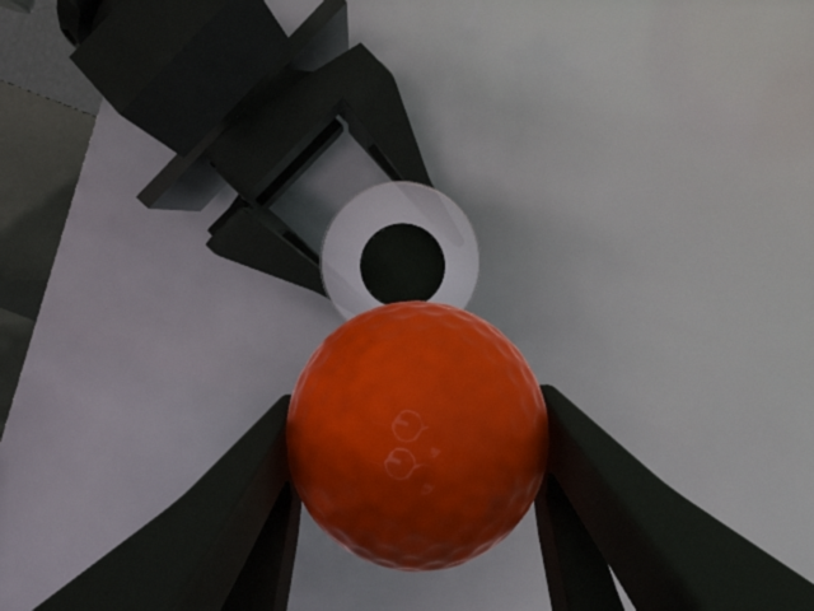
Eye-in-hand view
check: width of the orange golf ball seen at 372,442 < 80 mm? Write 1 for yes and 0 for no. 1
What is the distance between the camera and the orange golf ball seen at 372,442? around 70 mm
